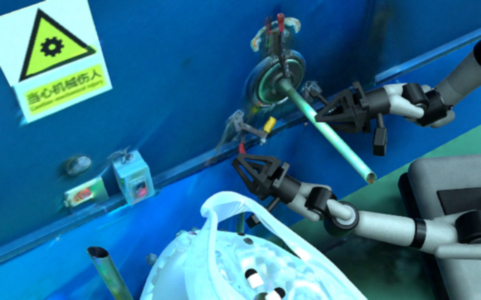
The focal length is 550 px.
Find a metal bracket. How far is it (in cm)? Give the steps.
Pixel: (275, 40)
Edge pixels: (276, 27), (276, 54)
Size in the image = 54 − 27 = 27 px
Actual size ≈ 5.3 cm
Distance = focal length × actual size / size in the image = 550 × 5.3 / 27 = 108.0 cm
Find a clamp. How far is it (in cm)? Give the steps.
Pixel: (234, 117)
Edge pixels: (235, 131), (236, 110)
Size in the image = √((236 − 235)² + (131 − 110)²) = 21 px
Actual size ≈ 4.7 cm
Distance = focal length × actual size / size in the image = 550 × 4.7 / 21 = 123.1 cm
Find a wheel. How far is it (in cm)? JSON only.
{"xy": [264, 69], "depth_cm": 112.5}
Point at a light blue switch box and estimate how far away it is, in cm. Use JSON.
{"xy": [131, 163], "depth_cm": 108.5}
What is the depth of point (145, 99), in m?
1.024
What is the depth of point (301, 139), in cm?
136.8
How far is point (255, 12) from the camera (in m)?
1.022
